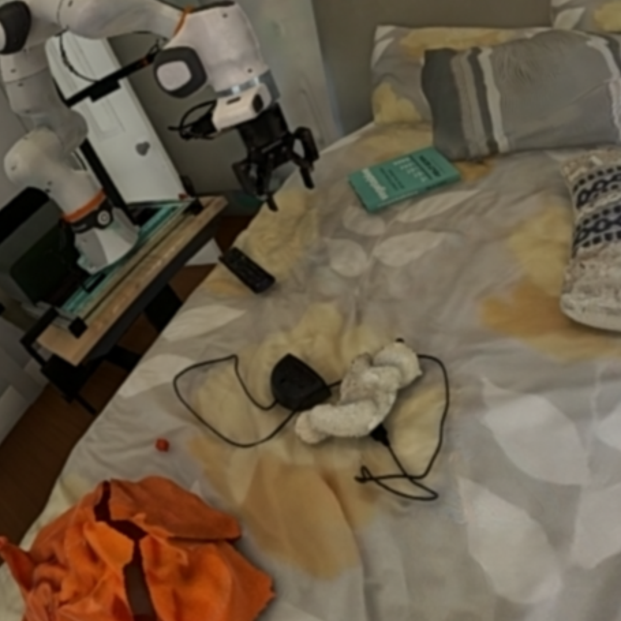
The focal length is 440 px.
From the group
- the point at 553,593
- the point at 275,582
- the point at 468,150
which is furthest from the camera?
the point at 468,150

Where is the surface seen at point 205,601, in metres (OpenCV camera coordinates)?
(-0.106, 0.296, 0.373)

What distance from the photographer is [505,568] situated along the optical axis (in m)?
0.396

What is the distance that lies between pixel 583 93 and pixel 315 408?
0.912m

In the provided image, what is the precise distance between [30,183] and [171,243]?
1.332 feet

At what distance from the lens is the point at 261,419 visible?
25.68 inches

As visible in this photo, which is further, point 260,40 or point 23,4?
point 260,40

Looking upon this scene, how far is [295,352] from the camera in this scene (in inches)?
29.17

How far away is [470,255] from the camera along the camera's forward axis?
76.8 cm

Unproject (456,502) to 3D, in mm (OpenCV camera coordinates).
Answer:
(175, 231, 476)

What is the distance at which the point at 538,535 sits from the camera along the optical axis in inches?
15.98

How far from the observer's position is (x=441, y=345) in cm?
65.7

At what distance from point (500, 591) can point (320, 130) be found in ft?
6.572

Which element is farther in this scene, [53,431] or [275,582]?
[53,431]

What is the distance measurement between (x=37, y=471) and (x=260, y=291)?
1580 millimetres

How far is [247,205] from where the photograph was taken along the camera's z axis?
8.562 ft

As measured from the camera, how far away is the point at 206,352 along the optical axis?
31.97 inches
